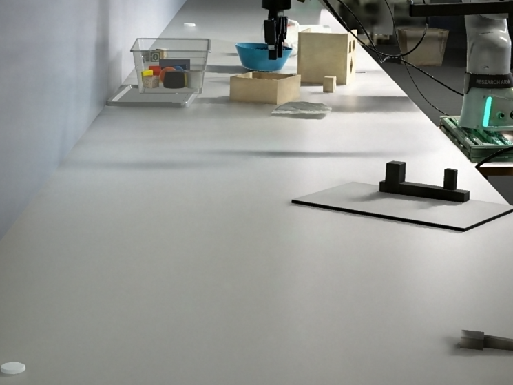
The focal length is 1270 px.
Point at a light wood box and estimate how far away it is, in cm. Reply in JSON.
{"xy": [263, 81], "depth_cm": 310.1}
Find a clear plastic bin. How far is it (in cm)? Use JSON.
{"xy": [165, 61], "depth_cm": 313.7}
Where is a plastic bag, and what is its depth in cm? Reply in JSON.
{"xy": [294, 107], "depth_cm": 301.8}
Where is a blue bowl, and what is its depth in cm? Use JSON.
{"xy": [262, 60], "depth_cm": 374.7}
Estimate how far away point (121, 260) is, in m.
1.652
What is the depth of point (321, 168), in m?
2.295
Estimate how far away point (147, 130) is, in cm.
268.7
